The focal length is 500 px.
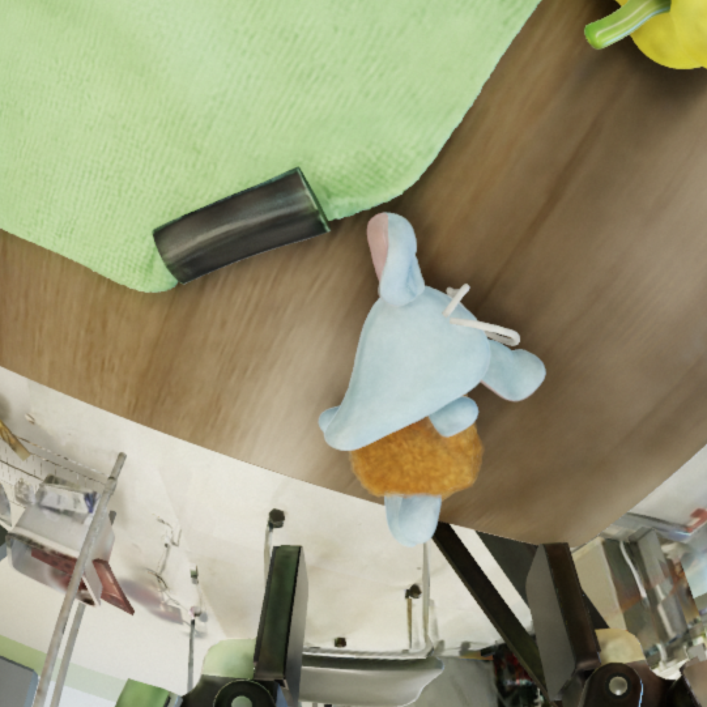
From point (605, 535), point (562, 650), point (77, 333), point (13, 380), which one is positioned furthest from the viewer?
point (605, 535)

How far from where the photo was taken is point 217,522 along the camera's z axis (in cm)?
150.3

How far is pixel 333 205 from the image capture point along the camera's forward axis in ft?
0.433

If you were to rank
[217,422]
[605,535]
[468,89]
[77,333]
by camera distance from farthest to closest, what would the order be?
[605,535] > [217,422] > [77,333] > [468,89]

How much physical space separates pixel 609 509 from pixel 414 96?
0.218 meters

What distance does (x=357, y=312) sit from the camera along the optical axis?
0.161 metres

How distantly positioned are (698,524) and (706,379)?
1.886 m

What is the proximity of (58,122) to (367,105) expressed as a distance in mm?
90

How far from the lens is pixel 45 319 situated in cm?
16.5

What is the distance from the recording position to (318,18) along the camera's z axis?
0.104m

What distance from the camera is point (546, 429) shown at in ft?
0.625

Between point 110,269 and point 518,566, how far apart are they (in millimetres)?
252

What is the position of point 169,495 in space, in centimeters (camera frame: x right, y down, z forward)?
(-57.1, 43.4, 142.8)

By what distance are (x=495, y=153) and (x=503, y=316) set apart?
0.055 metres

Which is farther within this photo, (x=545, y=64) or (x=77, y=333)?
(x=77, y=333)

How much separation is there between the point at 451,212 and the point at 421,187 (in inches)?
0.46

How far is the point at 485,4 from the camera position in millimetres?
100

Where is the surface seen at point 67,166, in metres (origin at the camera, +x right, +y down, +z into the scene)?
(-0.086, -0.057, 0.127)

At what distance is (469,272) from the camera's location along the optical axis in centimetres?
15.0

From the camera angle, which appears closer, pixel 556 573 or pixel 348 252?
pixel 556 573

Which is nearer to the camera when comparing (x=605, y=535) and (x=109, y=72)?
(x=109, y=72)

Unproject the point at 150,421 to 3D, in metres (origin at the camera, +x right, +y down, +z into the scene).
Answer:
(-0.085, 0.028, 0.196)

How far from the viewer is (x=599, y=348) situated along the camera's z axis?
0.165 meters
